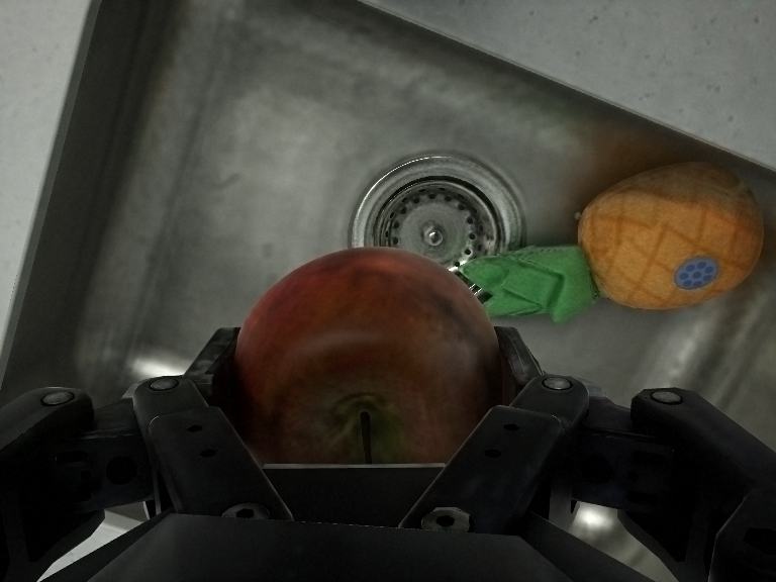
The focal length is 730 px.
### Is the plush pineapple seen at (681, 257) less than 10 centimeters from where the fingers end? Write 1 for yes and 0 for no.
0

